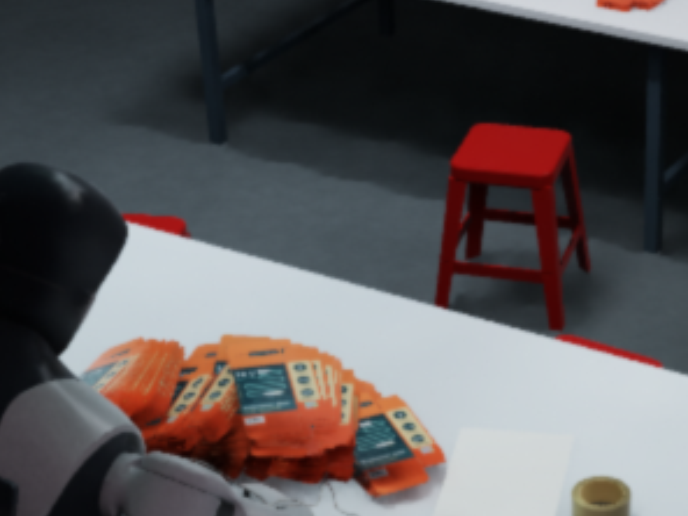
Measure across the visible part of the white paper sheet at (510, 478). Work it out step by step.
True size ≈ 20.9 cm
Edges: (446, 473), (561, 482)
Size in the image = √((561 − 446)² + (482 − 473)²) = 115 px
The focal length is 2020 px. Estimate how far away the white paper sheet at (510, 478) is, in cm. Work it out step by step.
Distance = focal length × true size ÷ size in the image = 2020 × 20.9 ÷ 115 = 367.1 cm
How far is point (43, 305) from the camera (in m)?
2.567
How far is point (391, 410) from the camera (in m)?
3.753
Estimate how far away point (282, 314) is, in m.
4.121
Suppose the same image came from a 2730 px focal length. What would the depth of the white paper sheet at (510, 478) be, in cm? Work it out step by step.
Distance = focal length × true size ÷ size in the image = 2730 × 20.9 ÷ 115 = 496.1 cm
